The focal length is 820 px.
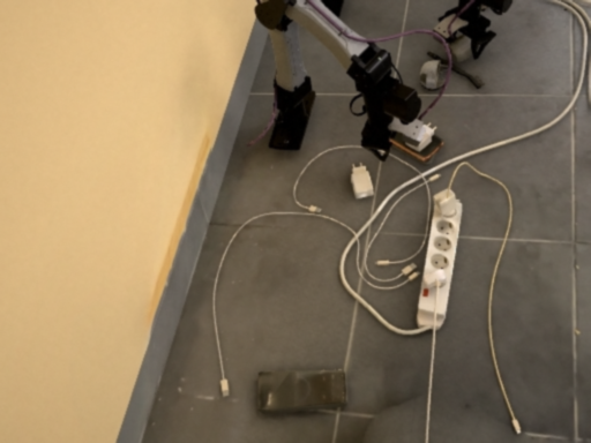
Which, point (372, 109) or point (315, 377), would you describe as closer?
point (315, 377)

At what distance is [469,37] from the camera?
2041 millimetres

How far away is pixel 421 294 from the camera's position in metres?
1.676

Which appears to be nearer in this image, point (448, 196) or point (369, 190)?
point (448, 196)

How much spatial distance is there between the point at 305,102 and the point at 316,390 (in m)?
0.803

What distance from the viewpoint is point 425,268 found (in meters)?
1.715

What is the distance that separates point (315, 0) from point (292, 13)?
54mm

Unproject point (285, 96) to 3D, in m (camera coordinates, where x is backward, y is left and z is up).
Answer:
(-1.945, 0.023, 0.299)

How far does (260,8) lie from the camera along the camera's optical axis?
173.2cm

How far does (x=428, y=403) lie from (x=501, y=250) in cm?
41.5

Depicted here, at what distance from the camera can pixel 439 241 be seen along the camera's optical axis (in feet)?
5.823

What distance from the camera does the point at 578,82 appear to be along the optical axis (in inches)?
79.06

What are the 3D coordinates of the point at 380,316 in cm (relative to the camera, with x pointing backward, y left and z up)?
(-170.2, -17.7, -19.9)

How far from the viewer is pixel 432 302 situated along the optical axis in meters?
1.664

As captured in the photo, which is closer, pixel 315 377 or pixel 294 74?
pixel 315 377

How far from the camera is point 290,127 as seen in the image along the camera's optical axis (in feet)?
6.716

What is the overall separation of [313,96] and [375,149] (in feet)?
1.143
